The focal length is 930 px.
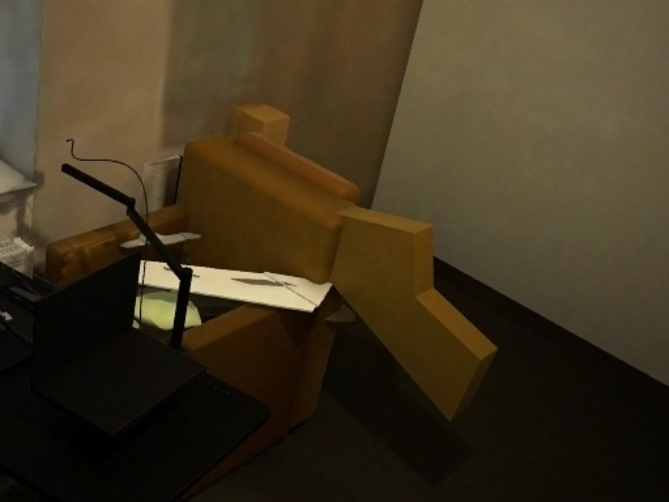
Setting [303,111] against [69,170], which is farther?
[303,111]

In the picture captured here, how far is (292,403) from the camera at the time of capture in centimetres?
337.6

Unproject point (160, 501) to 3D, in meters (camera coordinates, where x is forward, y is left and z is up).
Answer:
(2.071, 0.389, -0.557)

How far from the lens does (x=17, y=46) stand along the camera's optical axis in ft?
10.00

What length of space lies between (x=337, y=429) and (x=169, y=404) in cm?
135.0

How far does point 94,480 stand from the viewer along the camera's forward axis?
6.843ft

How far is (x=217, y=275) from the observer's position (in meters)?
3.04

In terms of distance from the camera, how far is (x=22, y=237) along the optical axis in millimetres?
3260

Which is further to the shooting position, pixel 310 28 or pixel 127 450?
pixel 310 28

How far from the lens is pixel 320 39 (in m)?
4.04

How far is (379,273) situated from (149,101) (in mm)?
1114

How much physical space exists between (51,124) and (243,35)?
0.90 m

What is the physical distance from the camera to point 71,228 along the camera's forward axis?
11.208 feet

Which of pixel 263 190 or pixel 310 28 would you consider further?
pixel 310 28

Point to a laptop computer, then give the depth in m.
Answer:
(73, 320), 2.193 m

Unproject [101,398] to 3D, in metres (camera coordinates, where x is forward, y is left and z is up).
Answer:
(2.165, 0.543, -0.342)

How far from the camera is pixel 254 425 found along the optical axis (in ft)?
7.76

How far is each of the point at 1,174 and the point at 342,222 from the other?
1188 millimetres
